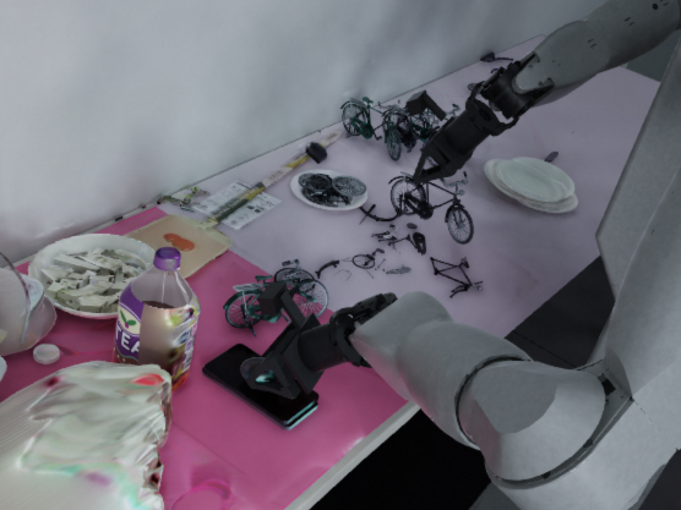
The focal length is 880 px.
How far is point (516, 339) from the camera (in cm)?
265.5
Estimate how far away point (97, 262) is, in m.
1.365
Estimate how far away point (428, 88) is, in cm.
212.9
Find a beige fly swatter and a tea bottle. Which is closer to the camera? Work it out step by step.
Beige fly swatter: pixel (176, 235), depth ~ 151.1 cm
Tea bottle: pixel (163, 305), depth ~ 112.4 cm
Depths: 112.4 < 151.1
Answer: tea bottle
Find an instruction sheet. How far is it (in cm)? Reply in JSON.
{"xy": [249, 215], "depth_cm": 158.9}
